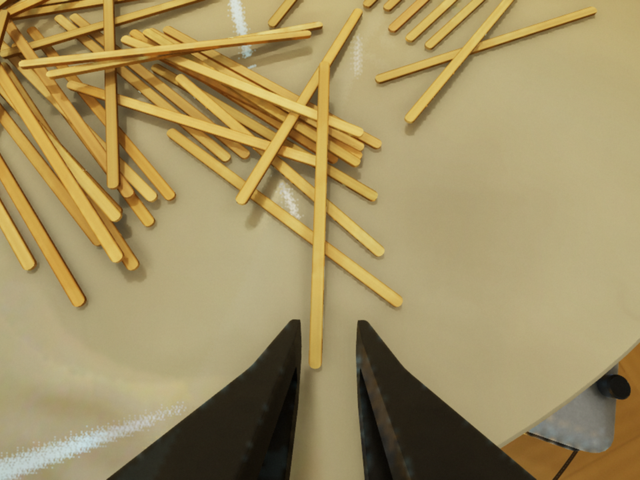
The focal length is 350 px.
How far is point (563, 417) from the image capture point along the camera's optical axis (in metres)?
0.599

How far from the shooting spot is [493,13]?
0.187 meters

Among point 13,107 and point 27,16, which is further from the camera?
point 27,16

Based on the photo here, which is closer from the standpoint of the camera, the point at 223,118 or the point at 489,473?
the point at 489,473

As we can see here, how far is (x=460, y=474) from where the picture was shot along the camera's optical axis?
0.047 meters

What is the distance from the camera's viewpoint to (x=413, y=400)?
6.5 centimetres

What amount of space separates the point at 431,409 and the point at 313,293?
0.264ft

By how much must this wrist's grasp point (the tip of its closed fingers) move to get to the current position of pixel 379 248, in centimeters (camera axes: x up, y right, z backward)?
(2.8, 2.2, -3.2)

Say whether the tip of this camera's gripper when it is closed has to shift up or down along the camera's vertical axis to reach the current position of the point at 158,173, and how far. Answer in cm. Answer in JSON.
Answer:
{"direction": "up", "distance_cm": 6.1}

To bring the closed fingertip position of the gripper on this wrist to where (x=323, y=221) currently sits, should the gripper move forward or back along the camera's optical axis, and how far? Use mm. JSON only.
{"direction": "forward", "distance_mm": 29}

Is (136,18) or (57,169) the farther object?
(136,18)

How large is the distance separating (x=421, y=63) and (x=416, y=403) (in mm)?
170

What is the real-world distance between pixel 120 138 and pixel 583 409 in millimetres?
784

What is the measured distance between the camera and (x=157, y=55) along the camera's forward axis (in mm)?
170

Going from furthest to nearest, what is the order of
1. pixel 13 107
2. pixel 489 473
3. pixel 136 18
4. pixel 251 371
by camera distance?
pixel 136 18 > pixel 13 107 > pixel 251 371 > pixel 489 473

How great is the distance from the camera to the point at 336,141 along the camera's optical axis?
0.532ft

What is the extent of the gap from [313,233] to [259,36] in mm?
107

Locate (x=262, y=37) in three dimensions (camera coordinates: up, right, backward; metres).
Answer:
(0.101, -0.029, -0.176)

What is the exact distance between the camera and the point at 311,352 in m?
0.134

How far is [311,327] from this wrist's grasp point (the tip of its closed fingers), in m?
0.022

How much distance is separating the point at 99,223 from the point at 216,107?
0.073m

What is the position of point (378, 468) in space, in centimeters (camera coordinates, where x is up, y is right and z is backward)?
(-5.7, 1.5, -8.7)

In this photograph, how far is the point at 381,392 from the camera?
6.8cm

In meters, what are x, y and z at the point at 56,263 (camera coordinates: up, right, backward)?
(-0.009, -0.109, -0.148)

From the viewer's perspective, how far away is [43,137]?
157 mm

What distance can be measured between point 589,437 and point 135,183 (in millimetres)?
787

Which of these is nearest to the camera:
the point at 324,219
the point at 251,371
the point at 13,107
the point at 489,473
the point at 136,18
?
the point at 489,473
